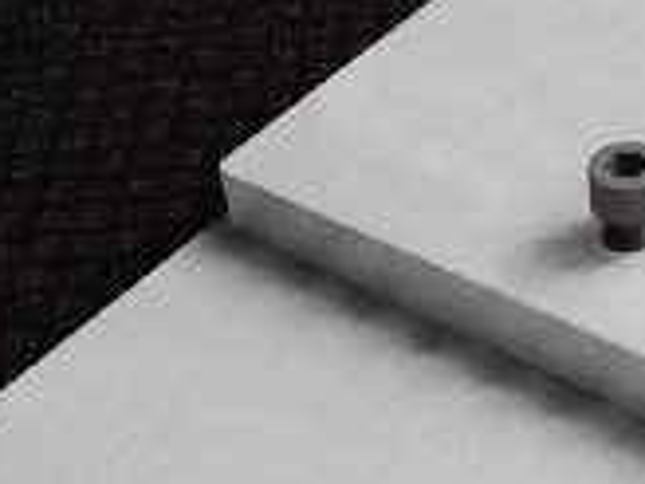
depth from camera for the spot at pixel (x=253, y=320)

~28.0cm

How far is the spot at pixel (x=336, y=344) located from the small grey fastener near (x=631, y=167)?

~5.9cm

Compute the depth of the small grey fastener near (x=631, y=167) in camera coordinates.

~25.5cm

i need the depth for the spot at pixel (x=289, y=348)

~27.3cm

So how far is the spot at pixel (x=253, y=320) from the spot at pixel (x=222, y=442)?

~2.8cm

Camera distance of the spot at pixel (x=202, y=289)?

~28.8cm

